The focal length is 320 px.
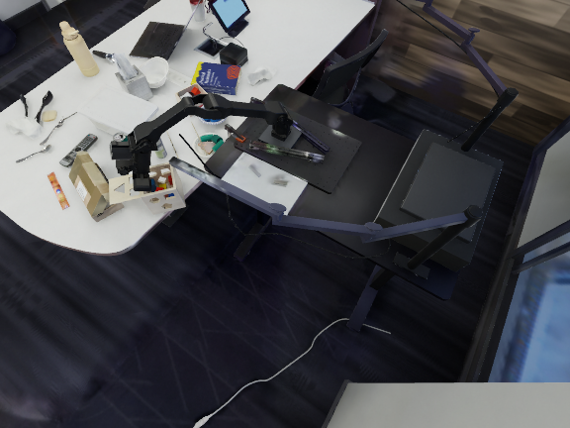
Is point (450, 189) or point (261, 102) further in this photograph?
point (261, 102)

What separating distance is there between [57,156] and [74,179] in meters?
0.247

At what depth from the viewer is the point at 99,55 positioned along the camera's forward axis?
1.756 m

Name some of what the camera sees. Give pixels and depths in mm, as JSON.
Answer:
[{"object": "blue book", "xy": [214, 78], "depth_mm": 1664}, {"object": "brown cardboard box", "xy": [85, 174], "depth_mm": 1255}, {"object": "grey tissue box", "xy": [129, 82], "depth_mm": 1499}, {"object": "wooden box", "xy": [163, 205], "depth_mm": 1317}, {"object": "yellow water bottle", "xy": [86, 67], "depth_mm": 1648}, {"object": "laptop", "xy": [154, 35], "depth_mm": 1873}]

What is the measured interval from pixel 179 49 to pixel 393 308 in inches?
78.84

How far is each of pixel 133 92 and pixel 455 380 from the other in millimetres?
2274

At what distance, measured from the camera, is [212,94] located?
1.043 meters

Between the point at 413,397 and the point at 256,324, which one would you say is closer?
the point at 413,397

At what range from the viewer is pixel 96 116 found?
1397 mm

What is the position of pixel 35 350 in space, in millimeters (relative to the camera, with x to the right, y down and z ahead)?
(-1394, 760, 1707)

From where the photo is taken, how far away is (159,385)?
5.448 ft

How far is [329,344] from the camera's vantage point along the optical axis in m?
1.808

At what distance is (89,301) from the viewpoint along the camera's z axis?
6.061 feet

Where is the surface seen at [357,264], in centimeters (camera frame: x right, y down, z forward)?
(46.7, 32.3, 204.9)

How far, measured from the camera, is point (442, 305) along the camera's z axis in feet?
6.393

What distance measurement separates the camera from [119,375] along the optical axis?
1672 millimetres

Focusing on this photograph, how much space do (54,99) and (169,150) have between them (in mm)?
728

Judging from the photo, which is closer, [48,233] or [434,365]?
[48,233]
